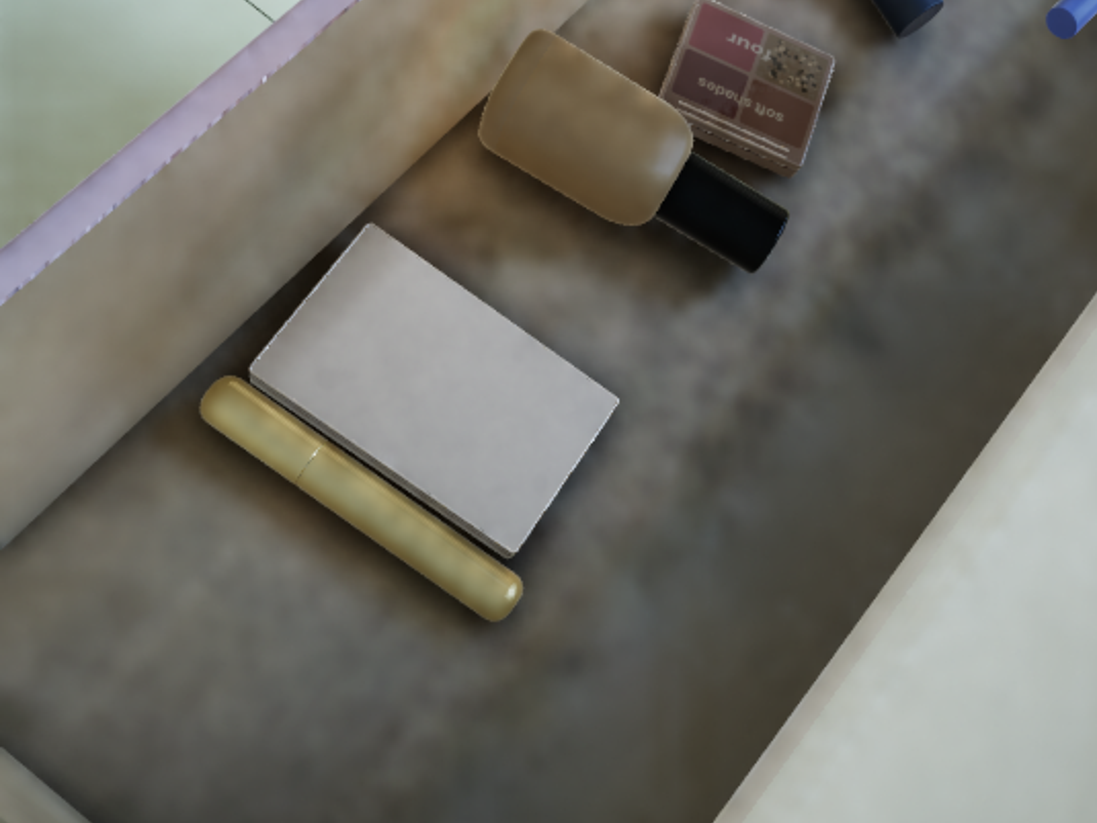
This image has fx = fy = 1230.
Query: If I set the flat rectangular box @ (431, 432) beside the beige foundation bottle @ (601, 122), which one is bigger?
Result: flat rectangular box
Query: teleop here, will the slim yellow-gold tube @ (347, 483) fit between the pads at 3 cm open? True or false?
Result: true
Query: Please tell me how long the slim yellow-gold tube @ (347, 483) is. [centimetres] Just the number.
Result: 7.9
